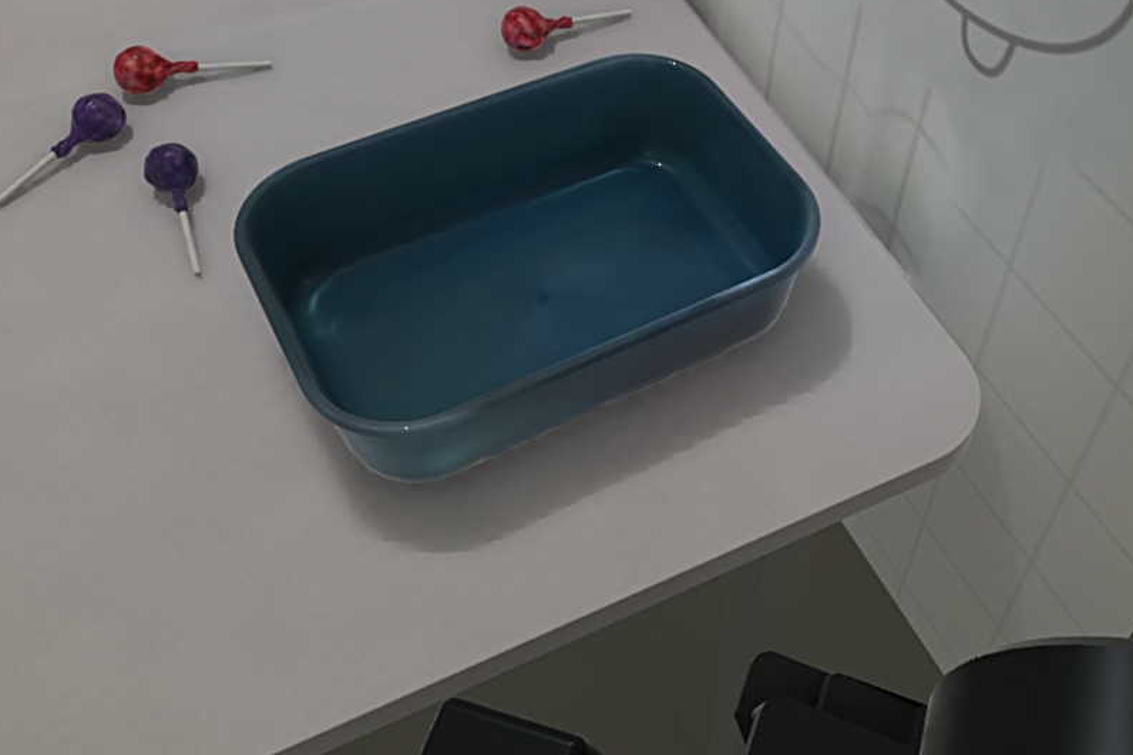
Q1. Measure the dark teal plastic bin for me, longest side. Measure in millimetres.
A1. 245mm.

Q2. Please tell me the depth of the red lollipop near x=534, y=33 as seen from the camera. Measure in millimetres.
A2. 712mm.

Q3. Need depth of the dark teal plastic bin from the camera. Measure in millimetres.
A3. 580mm.

